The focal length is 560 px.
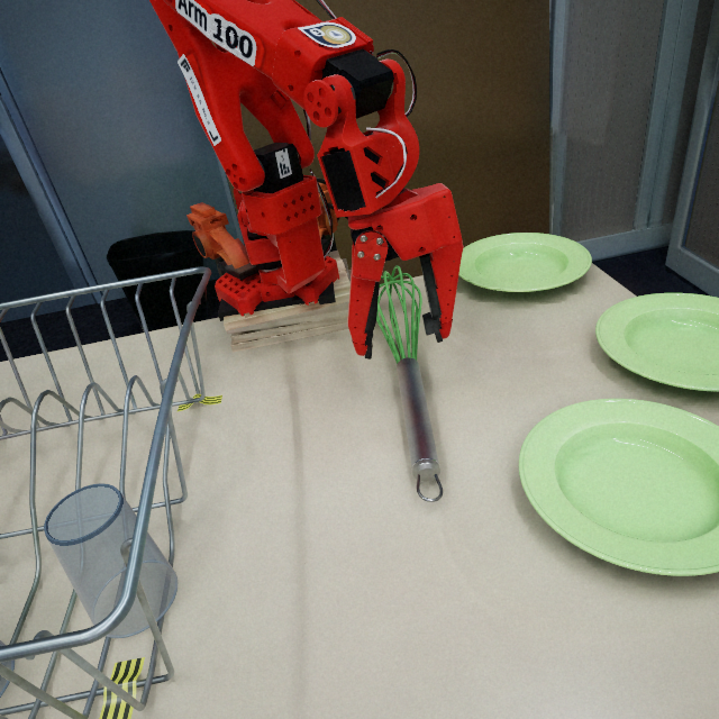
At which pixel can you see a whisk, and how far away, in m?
(416, 429), 0.355 m

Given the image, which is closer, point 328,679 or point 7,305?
point 328,679

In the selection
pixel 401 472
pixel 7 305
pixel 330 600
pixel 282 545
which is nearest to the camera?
pixel 330 600

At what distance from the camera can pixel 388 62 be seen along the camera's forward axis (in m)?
0.326

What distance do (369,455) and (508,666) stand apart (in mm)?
153

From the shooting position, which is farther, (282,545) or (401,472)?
(401,472)

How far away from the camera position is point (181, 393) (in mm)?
456

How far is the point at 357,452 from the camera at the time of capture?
37.2cm

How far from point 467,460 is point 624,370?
145 mm

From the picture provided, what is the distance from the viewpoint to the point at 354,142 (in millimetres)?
307

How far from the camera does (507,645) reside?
25.5 cm

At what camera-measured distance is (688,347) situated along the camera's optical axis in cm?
41.1

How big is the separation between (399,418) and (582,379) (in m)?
0.136

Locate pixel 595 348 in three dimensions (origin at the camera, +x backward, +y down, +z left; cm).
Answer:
(-43.0, -0.8, -18.2)

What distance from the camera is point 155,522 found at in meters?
0.345

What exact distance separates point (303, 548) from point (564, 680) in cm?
14.4

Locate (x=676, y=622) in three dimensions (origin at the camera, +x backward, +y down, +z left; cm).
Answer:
(-25.3, 12.0, -14.4)

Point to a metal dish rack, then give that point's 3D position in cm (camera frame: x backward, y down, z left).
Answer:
[130, 582], at (-19.5, 7.8, 8.0)

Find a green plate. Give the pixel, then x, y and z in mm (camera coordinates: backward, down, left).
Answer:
(660,498), at (-306, 76, -165)

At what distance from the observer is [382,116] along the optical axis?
0.342m
